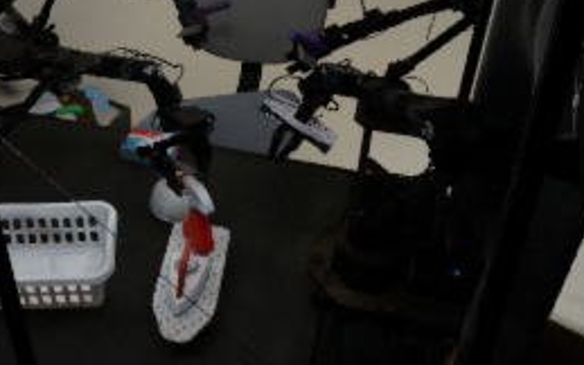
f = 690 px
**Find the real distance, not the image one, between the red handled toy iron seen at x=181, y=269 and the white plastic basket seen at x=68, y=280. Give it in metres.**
That's roughly 0.20m.

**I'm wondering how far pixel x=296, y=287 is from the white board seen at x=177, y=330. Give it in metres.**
That's roughly 0.26m.

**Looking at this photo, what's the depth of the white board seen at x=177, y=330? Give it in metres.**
1.20m.

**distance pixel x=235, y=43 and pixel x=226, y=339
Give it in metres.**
1.14m or so.

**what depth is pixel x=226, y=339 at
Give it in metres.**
The depth is 1.24m.

